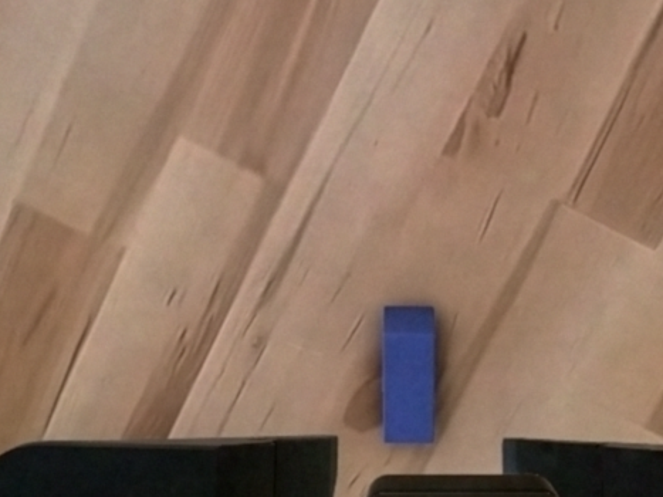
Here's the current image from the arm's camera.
L/R offset to point 311,405 from the tips in cm?
Answer: left: 3.9 cm
Aligning with point 124,24. Lateral correction? Vertical correction in cm?
Answer: left: 10.2 cm / up: 12.9 cm
How far apart are the jaw tips and the blue eraser in cm?
Answer: 5.6 cm
How far forward must the end effector still travel before its fingertips draw even with point 311,405 in cm?
Answer: 6.7 cm
Determine if the end effector, advanced 10 cm along its pointing direction, would still be short of point 124,24. (yes/no)
Answer: no
